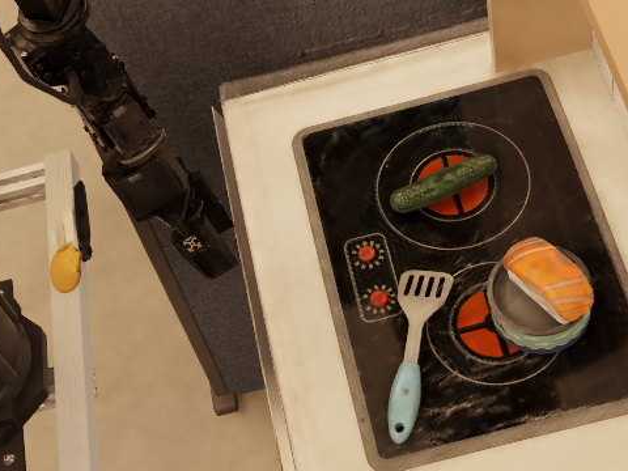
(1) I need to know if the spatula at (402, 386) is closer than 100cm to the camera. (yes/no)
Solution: yes
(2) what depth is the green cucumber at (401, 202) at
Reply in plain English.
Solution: Measured from the camera, the green cucumber at (401, 202) is 89.8cm away.
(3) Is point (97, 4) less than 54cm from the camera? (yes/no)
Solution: no
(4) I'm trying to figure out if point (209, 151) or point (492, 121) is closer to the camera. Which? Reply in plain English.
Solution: Comparing how far point (209, 151) and point (492, 121) are from the camera, the nearer is point (492, 121).
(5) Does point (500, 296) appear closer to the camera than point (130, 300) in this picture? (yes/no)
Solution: yes
